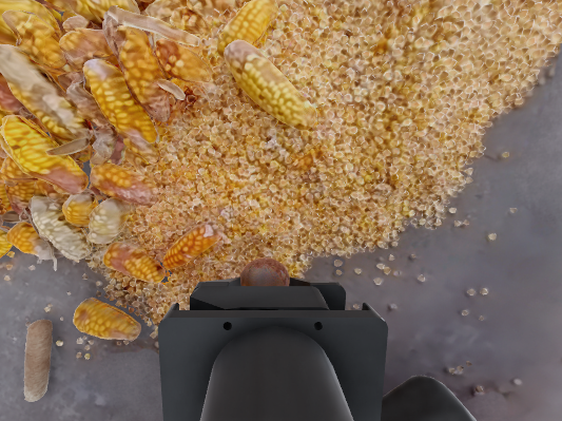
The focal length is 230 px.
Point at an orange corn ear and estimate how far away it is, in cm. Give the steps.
Position in the image: (176, 253)
Edge pixels: (163, 265), (217, 225)
Apparent size = √((217 − 163)² + (265 − 225)²) = 67 px
Real size ≈ 7.9 cm
Distance = focal length × real size ÷ apparent size = 230 × 7.9 ÷ 67 = 27.1 cm
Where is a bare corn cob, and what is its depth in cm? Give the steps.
Position in the image: (37, 349)
Edge pixels: (35, 400), (40, 319)
Apparent size = √((40 − 35)² + (400 − 319)²) = 81 px
Real size ≈ 11.0 cm
Distance = focal length × real size ÷ apparent size = 230 × 11.0 ÷ 81 = 31.2 cm
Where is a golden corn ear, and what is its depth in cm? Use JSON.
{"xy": [114, 99], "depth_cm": 20.9}
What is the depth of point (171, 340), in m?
0.104
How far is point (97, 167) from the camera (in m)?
0.242
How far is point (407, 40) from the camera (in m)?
0.224
